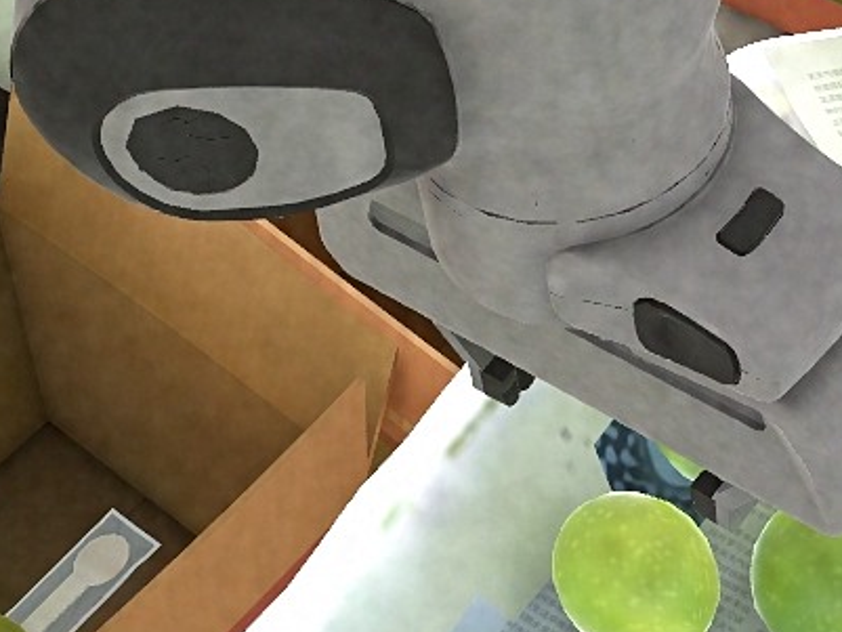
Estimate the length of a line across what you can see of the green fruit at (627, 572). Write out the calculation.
Physical span ≈ 5.7 cm
Edge pixels: (554, 547), (717, 604)
Span in pixels = √((717 - 554)² + (604 - 547)²) = 173 px
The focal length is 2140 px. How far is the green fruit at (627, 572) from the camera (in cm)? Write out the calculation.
Depth = focal length × physical span / span in pixels = 2140 × 5.7 / 173 = 70.5 cm
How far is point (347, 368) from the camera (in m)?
0.946
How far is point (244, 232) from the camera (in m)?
0.964
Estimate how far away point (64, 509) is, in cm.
118.4
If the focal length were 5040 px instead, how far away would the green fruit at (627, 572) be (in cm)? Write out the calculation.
Depth = focal length × physical span / span in pixels = 5040 × 5.7 / 173 = 166.1 cm
